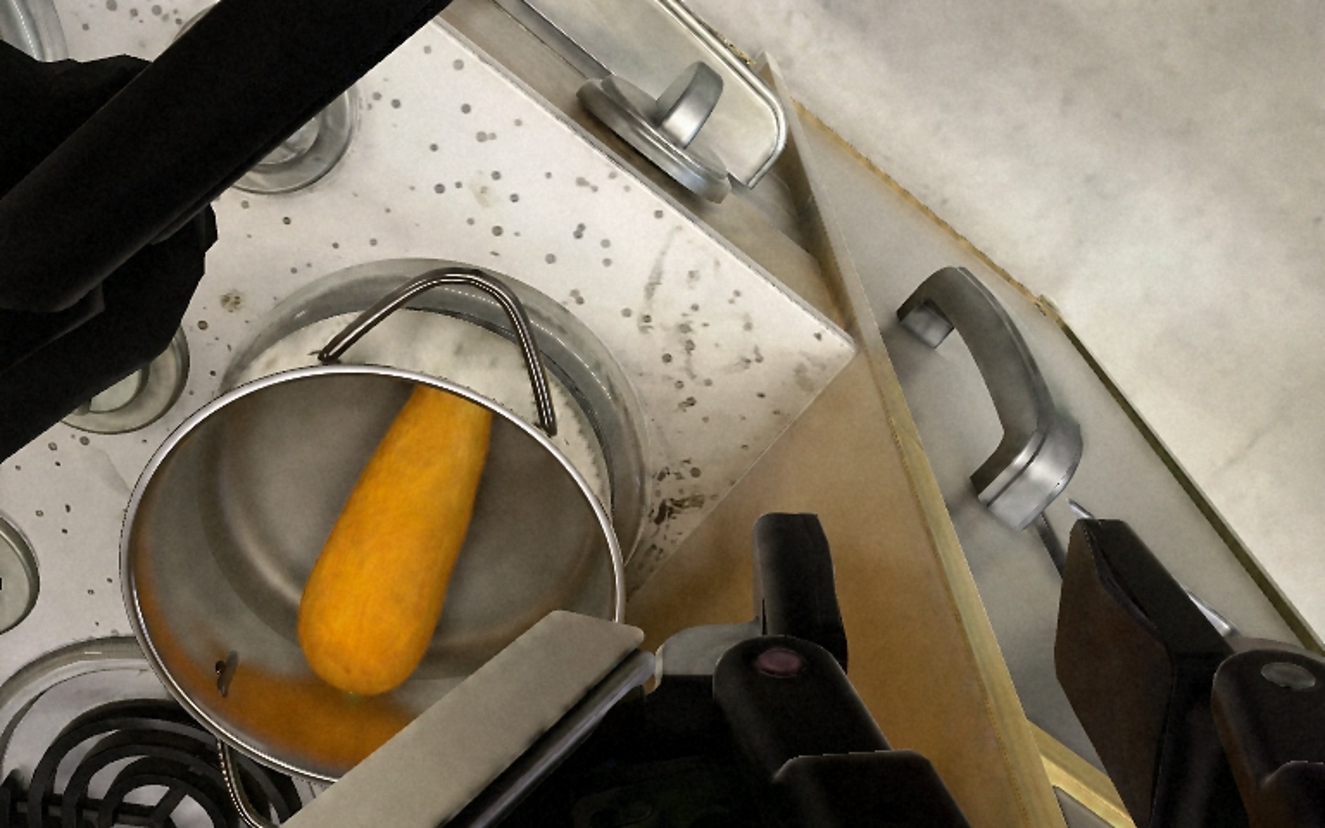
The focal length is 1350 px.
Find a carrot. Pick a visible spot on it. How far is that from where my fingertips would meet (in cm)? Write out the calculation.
Where the fingertips would meet: pixel (935, 578), depth ≈ 17.0 cm
Carrot: pixel (370, 609), depth ≈ 36.9 cm
Ahead = object depth - fingertip depth = 36.9 - 17.0 = 19.9 cm
Right of the fingertips ≈ -11.5 cm
Down from the fingertips ≈ 3.3 cm
Straight-line distance = √(ahead² + right² + down²) = √(19.9² + (-11.5)² + 3.3²) = 23.2 cm
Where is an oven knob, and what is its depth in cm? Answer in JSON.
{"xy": [689, 94], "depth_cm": 40.8}
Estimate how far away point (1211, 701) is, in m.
0.126
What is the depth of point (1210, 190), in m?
0.956
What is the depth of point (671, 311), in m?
0.399
